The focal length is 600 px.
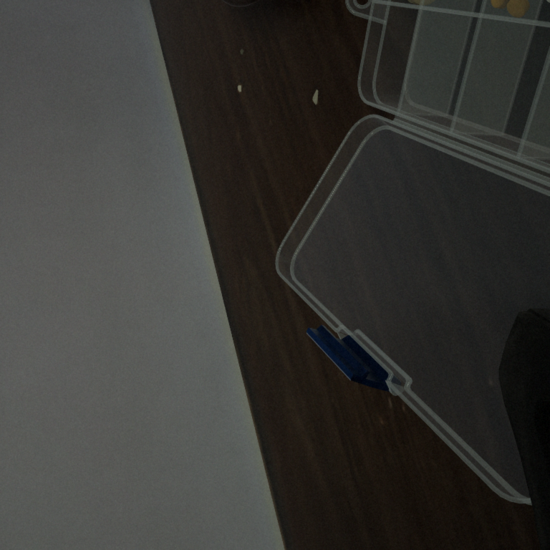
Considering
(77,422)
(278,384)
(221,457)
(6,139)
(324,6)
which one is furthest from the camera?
(6,139)

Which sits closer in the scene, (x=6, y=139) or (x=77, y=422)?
(x=77, y=422)

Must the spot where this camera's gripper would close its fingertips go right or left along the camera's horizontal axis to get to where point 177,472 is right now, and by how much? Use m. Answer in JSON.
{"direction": "left", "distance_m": 0.055}

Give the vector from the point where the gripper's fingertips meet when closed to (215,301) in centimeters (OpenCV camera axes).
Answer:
(-3.8, 0.8, 34.4)

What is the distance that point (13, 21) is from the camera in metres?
0.481

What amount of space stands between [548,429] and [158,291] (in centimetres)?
36.3

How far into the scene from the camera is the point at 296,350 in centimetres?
30.9

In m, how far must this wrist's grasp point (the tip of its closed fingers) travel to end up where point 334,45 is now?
0.195

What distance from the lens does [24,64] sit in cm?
46.7

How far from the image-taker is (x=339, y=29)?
0.251m

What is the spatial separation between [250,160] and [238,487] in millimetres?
208

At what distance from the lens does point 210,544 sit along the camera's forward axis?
14.50 inches

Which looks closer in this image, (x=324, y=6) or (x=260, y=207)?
(x=324, y=6)

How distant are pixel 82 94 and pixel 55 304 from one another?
18.1 centimetres

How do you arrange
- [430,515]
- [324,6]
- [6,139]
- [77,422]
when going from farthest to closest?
[6,139] → [77,422] → [324,6] → [430,515]

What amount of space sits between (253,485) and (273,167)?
209 millimetres

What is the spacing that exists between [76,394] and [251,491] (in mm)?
128

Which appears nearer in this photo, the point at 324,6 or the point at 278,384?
the point at 324,6

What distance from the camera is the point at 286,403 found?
324 millimetres

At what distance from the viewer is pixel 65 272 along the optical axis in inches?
16.05

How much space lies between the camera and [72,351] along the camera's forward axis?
387 mm

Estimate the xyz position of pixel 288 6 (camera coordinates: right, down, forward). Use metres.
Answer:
(0.007, -0.128, 0.288)

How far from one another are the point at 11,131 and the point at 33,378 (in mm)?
186

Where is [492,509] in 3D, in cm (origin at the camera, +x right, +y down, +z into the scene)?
(7.1, 7.6, 19.6)

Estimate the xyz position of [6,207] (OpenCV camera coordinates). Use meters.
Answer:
(-0.183, -0.046, 0.412)

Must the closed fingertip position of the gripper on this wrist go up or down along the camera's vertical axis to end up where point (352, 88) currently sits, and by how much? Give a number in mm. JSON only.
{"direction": "up", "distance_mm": 88}

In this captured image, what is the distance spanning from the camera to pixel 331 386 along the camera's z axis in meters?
0.280
